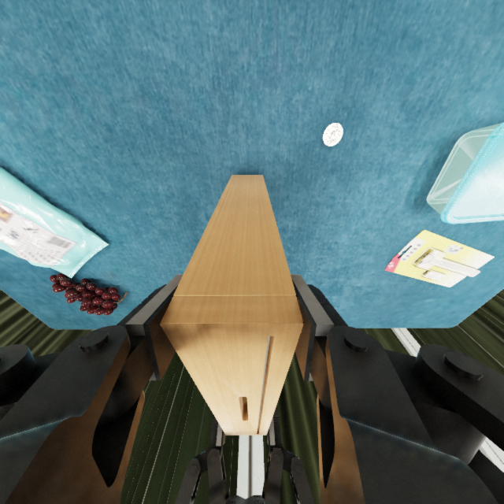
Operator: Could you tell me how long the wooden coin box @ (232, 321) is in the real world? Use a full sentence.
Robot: In the real world, the longest dimension of the wooden coin box @ (232, 321) is about 133 mm.
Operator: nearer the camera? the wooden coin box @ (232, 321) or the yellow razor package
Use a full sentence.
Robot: Comparing the wooden coin box @ (232, 321) and the yellow razor package, the smaller distance from the camera belongs to the wooden coin box.
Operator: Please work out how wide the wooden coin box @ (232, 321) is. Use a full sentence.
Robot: The wooden coin box @ (232, 321) is roughly 48 mm across.
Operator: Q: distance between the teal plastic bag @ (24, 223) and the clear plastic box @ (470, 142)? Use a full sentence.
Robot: The segment joining the teal plastic bag @ (24, 223) and the clear plastic box @ (470, 142) has a length of 646 mm.
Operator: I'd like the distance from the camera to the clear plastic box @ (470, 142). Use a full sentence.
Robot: From the lens, the clear plastic box @ (470, 142) is about 207 mm away.
